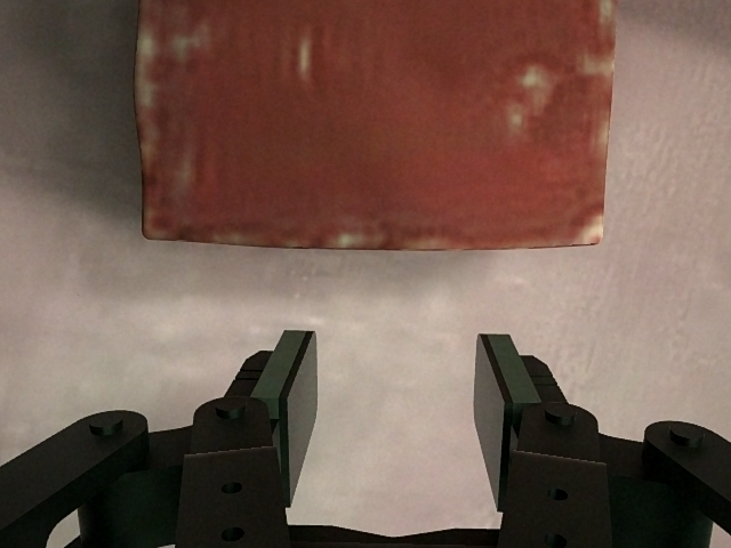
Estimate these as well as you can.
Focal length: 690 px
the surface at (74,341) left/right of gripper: left
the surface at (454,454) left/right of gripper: right
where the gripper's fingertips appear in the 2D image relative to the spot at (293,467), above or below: above
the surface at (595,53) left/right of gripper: right
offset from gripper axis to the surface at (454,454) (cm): right 2.0, down 5.8
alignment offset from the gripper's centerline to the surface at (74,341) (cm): left 9.6, down 1.1
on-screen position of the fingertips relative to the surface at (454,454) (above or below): above
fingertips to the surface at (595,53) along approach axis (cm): 3.6
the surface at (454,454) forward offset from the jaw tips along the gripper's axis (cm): 6.8
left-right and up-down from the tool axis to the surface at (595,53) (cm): right 4.8, up 7.1
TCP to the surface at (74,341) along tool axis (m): 0.051
